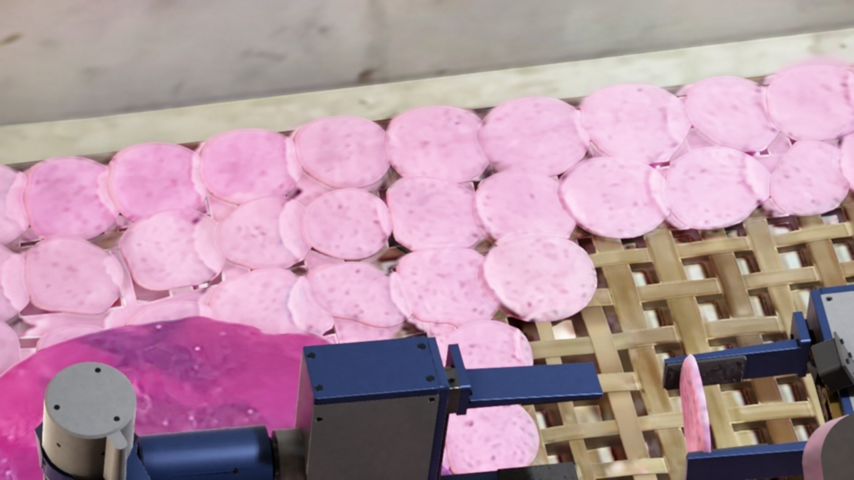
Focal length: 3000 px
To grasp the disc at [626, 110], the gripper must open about eight centimetres.
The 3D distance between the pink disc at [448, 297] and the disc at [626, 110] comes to twenty-three centimetres.
